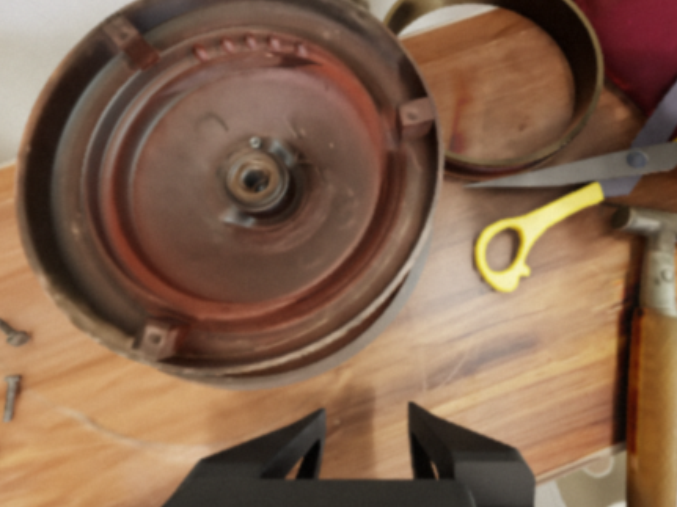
**What depth would a depth sensor at the camera report for pixel 674,181?
1: 20.4 centimeters
2: 43.9 centimeters**
1: 20.4 centimeters

**Please tell me the depth of pixel 423,193 as seen from the camera.
1: 16.6 centimeters
2: 5.4 centimeters
3: 9.5 centimeters**
1: 16.6 centimeters

**Distance of the metal ring at 553,7 from the lens?
1: 13.6 centimeters
2: 22.9 centimeters**
2: 22.9 centimeters

